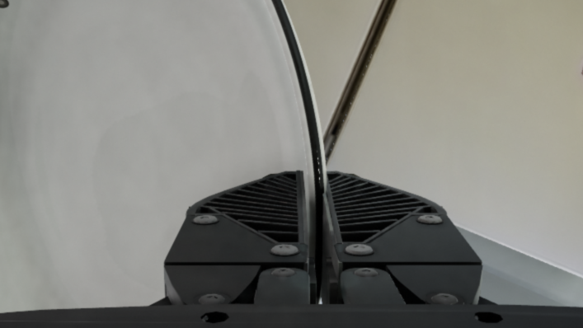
estimated depth of pixel x=364, y=38 (metres): 1.24
pixel x=356, y=169 depth value (metres): 1.33
pixel x=82, y=81 to pixel x=422, y=89 straight line (metres): 1.04
